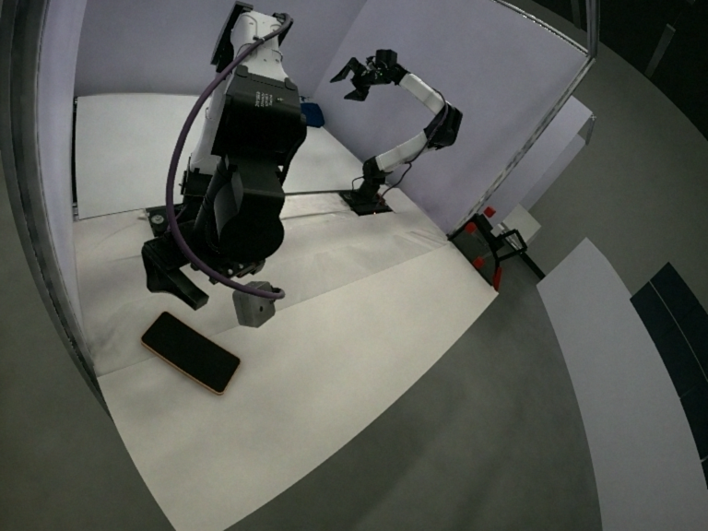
Under 1.7 metres from the camera, the surface at (300, 253)? Return JSON.
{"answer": true}

What depth would a depth sensor at the camera report for the flat rounded slab at (206, 369)? (in metres) Return JSON.
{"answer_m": 0.426}

depth of the surface at (96, 477)
(in metres) Return JSON.
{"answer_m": 0.617}

The surface at (26, 355) or the surface at (256, 102): which one is farther away from the camera? Return JSON.
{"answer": "surface at (26, 355)"}

camera-to-surface at (346, 203) minus camera-to-surface at (295, 228)? (in metres) Return JSON.
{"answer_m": 0.224}

Compute the depth of the surface at (261, 136) in camera coordinates. (in metres) Return JSON.
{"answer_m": 0.259}

